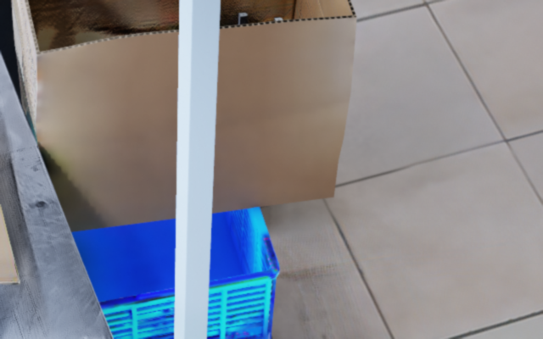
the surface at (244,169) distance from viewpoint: 2.65 meters
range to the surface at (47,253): 2.37 meters
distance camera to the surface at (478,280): 3.39 meters
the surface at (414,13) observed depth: 3.83 meters
